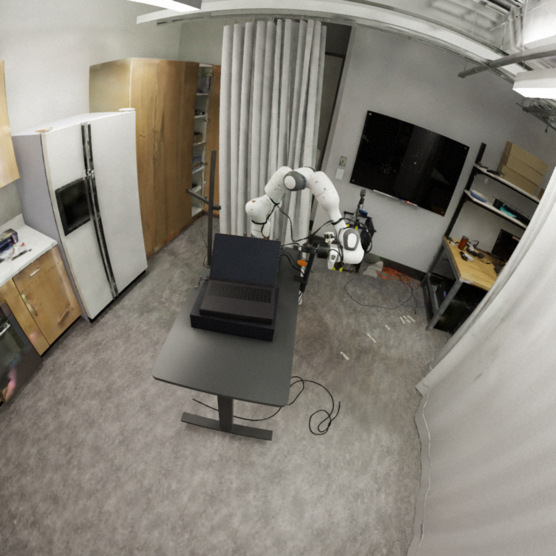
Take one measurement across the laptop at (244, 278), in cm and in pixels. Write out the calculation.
True span: about 34.0 cm
Edges: (209, 274), (275, 282)
Span in pixels = sqrt((275 - 209)^2 + (282 - 274)^2) = 66 px
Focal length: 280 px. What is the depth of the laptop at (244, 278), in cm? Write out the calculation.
Depth = focal length * true span / span in pixels = 280 * 34.0 / 66 = 144.2 cm
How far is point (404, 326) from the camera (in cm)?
273.6
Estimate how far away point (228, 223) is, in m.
2.525
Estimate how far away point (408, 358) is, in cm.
240.3
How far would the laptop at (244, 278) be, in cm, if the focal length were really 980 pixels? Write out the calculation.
Depth = focal length * true span / span in pixels = 980 * 34.0 / 66 = 504.8 cm
